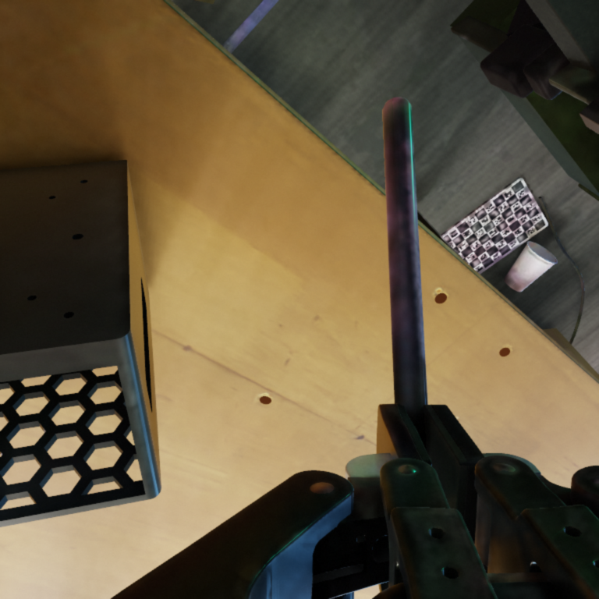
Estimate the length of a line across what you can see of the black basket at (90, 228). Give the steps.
Physical span: about 14.9 cm
Opposite edges: (59, 165), (81, 512)
Apparent span = sqrt((81 - 59)^2 + (512 - 165)^2) = 348 px
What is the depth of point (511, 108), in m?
1.297
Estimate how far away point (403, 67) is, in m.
1.190
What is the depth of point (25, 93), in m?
0.261
